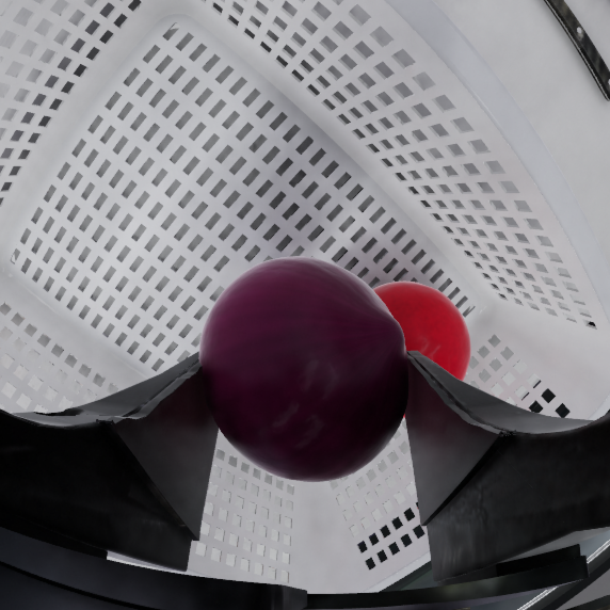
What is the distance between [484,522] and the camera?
68 millimetres

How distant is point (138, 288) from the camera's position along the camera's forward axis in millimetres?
230

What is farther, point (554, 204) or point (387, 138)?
point (387, 138)

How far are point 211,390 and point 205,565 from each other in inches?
6.04

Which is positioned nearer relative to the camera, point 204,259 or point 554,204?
point 554,204

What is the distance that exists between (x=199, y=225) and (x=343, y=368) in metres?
0.142

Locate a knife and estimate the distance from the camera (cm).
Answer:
(560, 12), 17.8 cm

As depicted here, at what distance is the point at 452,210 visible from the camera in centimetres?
19.1

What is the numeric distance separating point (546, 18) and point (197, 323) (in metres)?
0.301

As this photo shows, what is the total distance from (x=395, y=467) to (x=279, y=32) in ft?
0.860

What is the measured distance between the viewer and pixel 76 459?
0.058 m

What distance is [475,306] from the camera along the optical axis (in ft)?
0.862

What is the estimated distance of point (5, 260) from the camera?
206 millimetres

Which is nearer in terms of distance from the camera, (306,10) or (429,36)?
(429,36)

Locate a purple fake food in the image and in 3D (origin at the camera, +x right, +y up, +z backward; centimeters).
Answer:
(343, 368), at (1.0, -1.7, -10.8)

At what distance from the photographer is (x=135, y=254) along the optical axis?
0.716 ft

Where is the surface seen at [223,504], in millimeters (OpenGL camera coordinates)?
(-52, -126, -235)

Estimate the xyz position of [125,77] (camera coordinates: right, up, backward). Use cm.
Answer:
(-9.5, 11.8, -17.8)

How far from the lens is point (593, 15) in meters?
0.186
